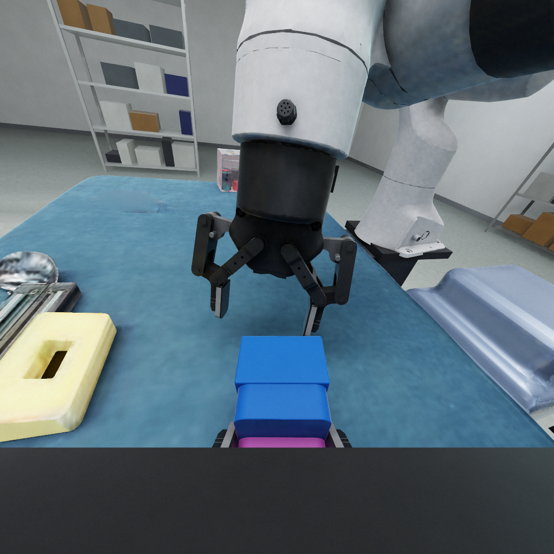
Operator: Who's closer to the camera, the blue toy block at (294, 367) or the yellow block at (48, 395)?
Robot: the blue toy block
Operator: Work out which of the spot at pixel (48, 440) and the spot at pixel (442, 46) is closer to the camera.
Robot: the spot at pixel (442, 46)
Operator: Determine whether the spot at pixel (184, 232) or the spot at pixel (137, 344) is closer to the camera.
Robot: the spot at pixel (137, 344)
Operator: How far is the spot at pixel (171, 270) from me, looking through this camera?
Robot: 37 centimeters
